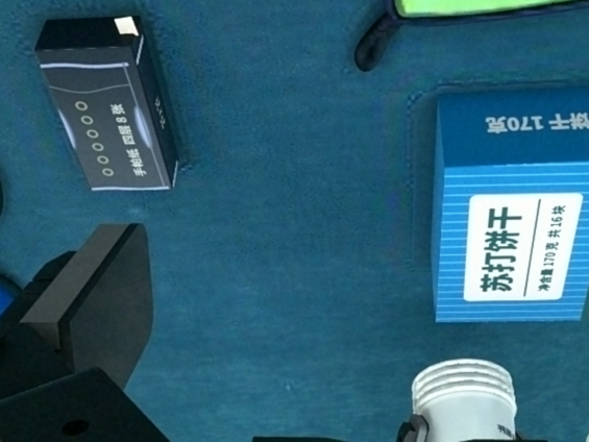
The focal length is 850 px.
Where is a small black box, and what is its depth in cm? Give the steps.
Location: (94, 108)
Edge pixels: (61, 117), (160, 90)
Span in pixels = √((160 − 61)² + (117 − 90)²) = 103 px
Physical span ≈ 5.6 cm
Depth = focal length × physical span ÷ span in pixels = 850 × 5.6 ÷ 103 = 46.2 cm
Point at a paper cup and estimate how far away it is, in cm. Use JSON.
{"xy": [480, 379], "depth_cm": 56.6}
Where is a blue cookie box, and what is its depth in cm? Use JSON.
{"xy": [518, 241], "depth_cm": 50.0}
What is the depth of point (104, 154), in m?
0.493
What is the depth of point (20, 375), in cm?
9.7
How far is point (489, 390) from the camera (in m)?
0.563
